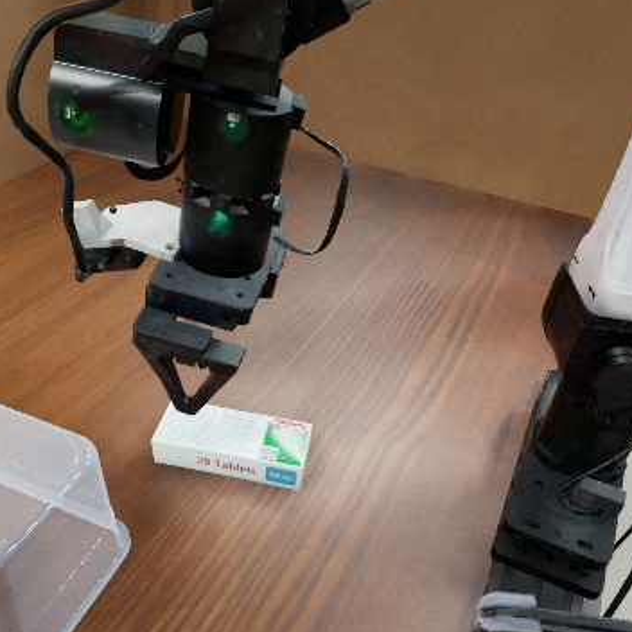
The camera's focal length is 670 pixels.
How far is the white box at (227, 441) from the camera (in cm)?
53.2
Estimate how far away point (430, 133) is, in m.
0.971
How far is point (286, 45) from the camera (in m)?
0.314
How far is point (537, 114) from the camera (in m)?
0.896
